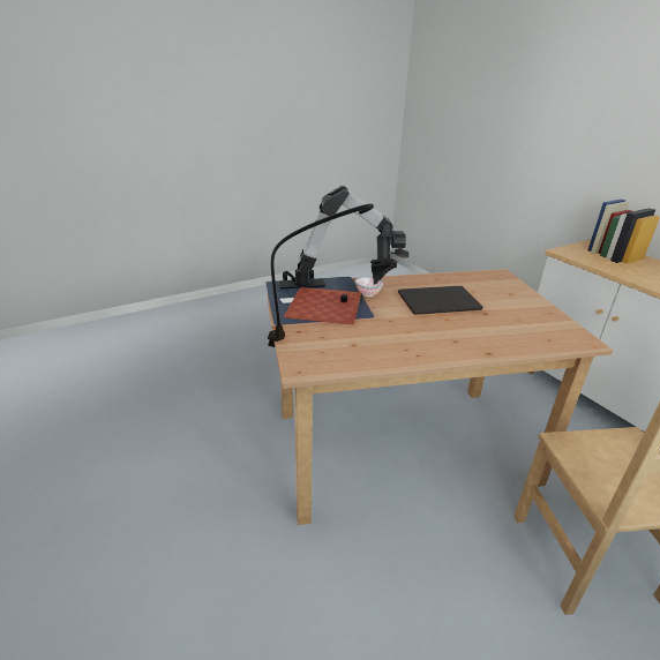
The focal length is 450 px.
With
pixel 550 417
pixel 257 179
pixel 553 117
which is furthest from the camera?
pixel 257 179

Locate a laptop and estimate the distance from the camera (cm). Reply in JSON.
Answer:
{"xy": [434, 301], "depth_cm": 187.5}

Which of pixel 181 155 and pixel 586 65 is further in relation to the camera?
pixel 181 155

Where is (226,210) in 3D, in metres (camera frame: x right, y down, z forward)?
(-0.746, -0.867, 3.286)

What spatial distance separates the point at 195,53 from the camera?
8.988 ft

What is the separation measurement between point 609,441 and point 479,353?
1.895 ft

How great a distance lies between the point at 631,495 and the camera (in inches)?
48.31

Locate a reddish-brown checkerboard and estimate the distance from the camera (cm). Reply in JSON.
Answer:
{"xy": [332, 308], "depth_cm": 182.3}

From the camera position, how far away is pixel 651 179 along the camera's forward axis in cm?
224.1

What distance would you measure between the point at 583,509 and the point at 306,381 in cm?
96.5

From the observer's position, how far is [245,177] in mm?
3242

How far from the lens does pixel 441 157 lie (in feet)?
11.254

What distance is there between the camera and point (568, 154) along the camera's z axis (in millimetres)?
2576

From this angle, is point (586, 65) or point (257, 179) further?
point (257, 179)

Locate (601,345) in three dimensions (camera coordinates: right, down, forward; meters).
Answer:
(0.999, 0.057, 1.636)

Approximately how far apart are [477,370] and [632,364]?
1.063 m

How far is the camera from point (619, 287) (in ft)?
6.893

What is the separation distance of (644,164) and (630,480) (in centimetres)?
181.6

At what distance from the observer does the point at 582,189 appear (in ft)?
8.393
